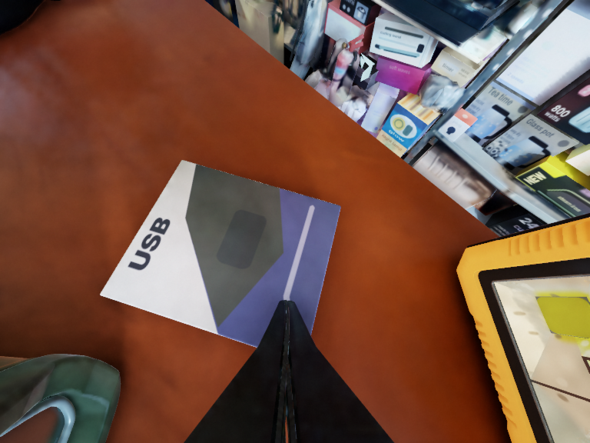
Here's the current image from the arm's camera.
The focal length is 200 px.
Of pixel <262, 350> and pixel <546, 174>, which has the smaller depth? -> Of pixel <262, 350> and pixel <546, 174>, the shallower in depth is pixel <262, 350>.
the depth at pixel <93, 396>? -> The scene depth at pixel <93, 396> is 10.5 cm.
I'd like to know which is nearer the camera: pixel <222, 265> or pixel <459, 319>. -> Between pixel <459, 319> and pixel <222, 265>, the nearer to the camera turns out to be pixel <222, 265>.
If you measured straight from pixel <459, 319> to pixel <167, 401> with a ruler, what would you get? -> In the real scene, pixel <459, 319> and pixel <167, 401> are separated by 20.3 cm, point to point.
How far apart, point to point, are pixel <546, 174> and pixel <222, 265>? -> The segment joining pixel <546, 174> and pixel <222, 265> has a length of 135.7 cm.
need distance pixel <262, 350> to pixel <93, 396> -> Taking depth into account, pixel <262, 350> and pixel <93, 396> are 12.3 cm apart.
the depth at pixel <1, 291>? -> The depth of pixel <1, 291> is 13.6 cm.
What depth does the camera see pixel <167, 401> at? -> Along the camera's viewing axis, pixel <167, 401> is 12.0 cm out.
